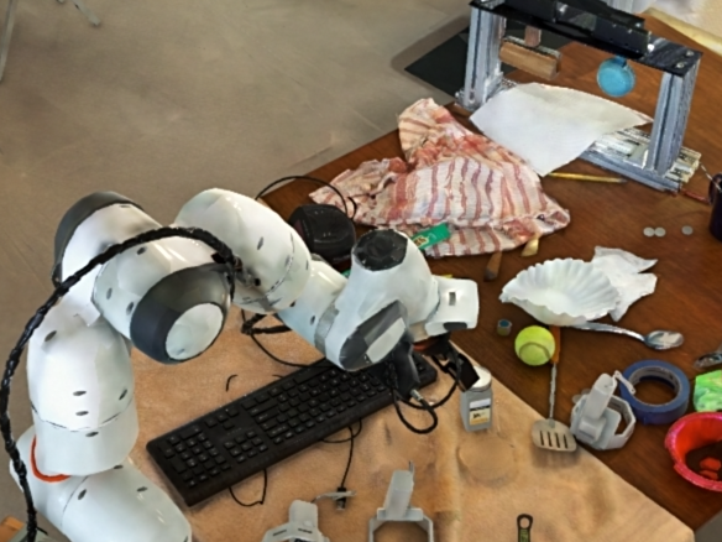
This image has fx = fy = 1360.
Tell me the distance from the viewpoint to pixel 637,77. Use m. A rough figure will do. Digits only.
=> 2.8
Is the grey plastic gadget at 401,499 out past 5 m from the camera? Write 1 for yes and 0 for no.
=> 0
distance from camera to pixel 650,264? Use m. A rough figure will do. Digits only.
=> 2.4
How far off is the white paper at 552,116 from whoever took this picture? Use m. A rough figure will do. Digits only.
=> 2.6
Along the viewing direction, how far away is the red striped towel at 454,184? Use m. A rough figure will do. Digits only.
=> 2.4
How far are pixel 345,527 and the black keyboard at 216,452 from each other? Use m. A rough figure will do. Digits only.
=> 0.2
